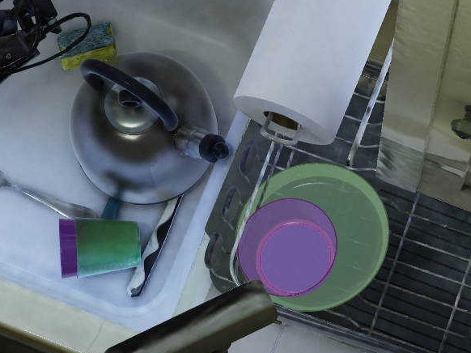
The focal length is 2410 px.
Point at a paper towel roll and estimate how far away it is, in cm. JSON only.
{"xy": [305, 44], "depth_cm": 237.2}
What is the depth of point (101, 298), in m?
3.120
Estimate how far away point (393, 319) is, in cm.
292.3
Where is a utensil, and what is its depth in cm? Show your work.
Position in the image: (153, 248)
Opposite edges: (131, 297), (176, 197)
Size in the image = √((176 - 131)² + (297 - 197)²) = 110 px
Actual size ≈ 14.4 cm
Distance from the camera = focal length × actual size / size in the image = 2410 × 14.4 / 110 = 315.5 cm
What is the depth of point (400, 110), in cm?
235.4
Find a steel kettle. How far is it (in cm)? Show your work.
Position in the image: (152, 180)
Opposite edges: (144, 52), (144, 205)
Size in the image = 205 - 52 = 153 px
Actual size ≈ 20.2 cm
Distance from the camera = focal length × actual size / size in the image = 2410 × 20.2 / 153 = 318.2 cm
